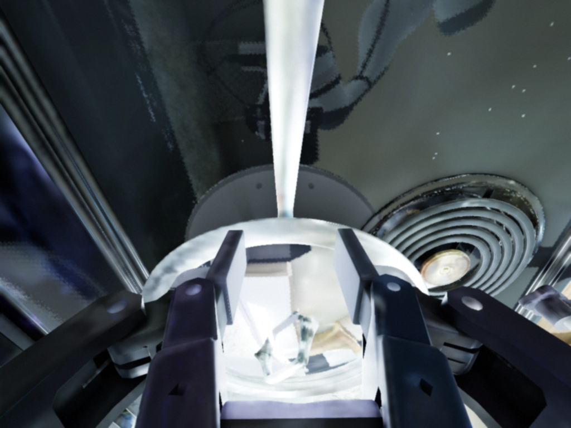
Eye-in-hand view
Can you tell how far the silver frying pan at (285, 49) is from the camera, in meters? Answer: 0.102
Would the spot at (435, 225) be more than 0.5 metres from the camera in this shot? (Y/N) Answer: N
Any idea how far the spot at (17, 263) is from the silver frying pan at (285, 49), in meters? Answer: 0.257
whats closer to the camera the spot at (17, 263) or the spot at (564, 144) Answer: spot at (17, 263)
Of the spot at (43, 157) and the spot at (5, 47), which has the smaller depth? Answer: spot at (5, 47)
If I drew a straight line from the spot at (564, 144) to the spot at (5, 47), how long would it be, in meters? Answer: 0.477
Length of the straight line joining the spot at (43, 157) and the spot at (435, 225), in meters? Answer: 0.381
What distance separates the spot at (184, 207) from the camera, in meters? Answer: 0.248
